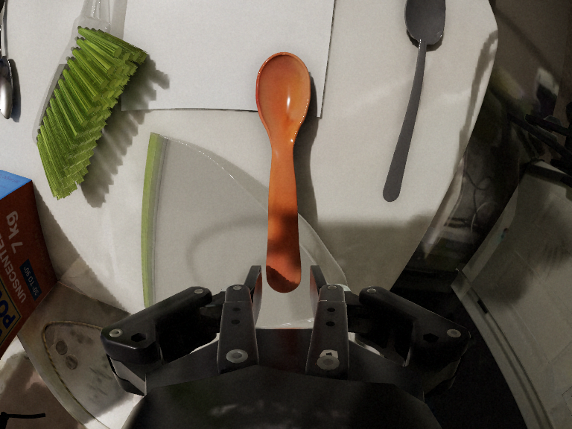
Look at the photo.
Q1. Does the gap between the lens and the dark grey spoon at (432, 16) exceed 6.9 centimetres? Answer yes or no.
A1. Yes

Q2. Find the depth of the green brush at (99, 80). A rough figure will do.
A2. Along the camera's viewing axis, the green brush at (99, 80) is 11 centimetres out.

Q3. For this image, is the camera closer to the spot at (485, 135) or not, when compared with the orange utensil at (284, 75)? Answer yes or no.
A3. No

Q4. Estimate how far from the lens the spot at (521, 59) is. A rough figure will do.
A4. Looking through the camera, the spot at (521, 59) is about 76 centimetres away.

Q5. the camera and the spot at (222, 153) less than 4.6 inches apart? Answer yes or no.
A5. No

